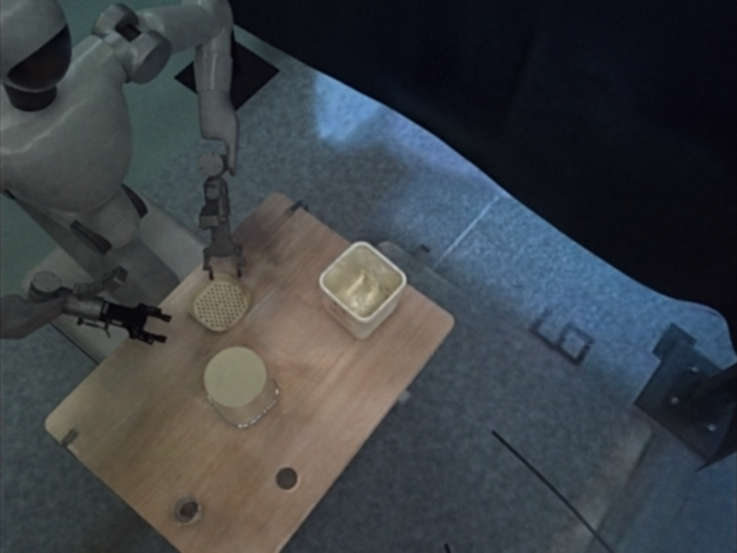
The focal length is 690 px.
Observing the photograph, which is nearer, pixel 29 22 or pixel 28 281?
pixel 29 22

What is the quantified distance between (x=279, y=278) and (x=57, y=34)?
2.708 ft

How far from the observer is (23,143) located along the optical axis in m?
1.182

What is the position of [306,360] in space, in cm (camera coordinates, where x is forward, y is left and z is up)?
(163.0, 14.7, -20.0)

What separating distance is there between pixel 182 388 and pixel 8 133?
0.678 metres

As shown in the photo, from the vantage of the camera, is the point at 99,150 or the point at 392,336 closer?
the point at 99,150

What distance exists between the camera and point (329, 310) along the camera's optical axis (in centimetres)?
165.9

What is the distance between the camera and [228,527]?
1.466m

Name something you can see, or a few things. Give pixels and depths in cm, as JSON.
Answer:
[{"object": "cream perforated strainer tray", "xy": [230, 301], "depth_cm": 168.1}, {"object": "cream bin", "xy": [230, 394], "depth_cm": 145.6}, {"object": "clear plastic cup", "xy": [175, 518], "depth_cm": 141.9}]

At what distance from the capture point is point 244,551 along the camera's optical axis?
4.749 ft

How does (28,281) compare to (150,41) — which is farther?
(28,281)

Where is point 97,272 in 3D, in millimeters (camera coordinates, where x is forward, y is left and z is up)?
(1879, 743, 12)

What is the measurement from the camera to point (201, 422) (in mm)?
1558

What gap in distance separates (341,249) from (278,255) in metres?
0.160

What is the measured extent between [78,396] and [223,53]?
2.799 ft

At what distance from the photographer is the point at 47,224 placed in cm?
177.6

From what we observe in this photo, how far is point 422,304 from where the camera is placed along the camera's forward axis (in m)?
1.702

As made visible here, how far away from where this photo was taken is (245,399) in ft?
4.763
